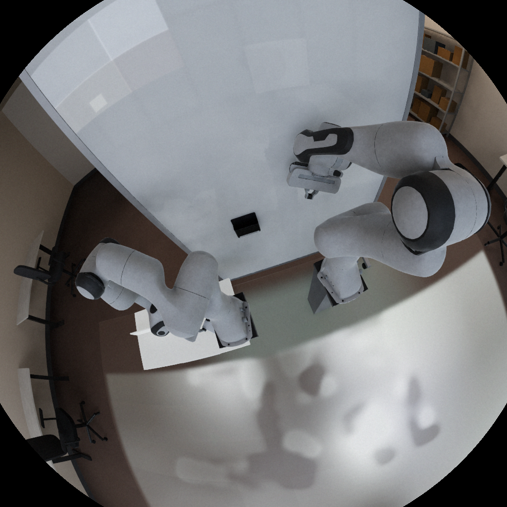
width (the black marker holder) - 5.2 inches
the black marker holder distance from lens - 39.9 inches
